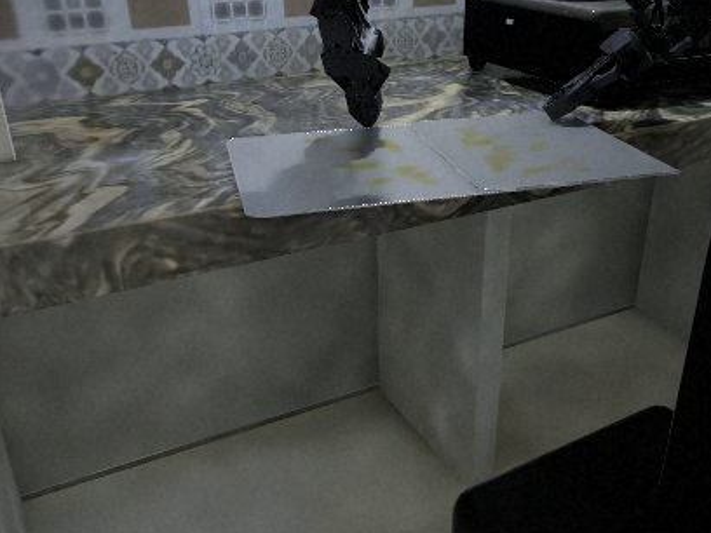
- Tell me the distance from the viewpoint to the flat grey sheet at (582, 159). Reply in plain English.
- I'd say 1.03 m.
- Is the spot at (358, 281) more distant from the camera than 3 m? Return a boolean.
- False
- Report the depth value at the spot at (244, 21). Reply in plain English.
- Looks like 1.50 m.
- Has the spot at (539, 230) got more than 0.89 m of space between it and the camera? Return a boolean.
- True
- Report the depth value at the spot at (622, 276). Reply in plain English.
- 2.34 m, roughly.
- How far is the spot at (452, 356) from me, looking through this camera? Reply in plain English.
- Depth: 1.61 m.
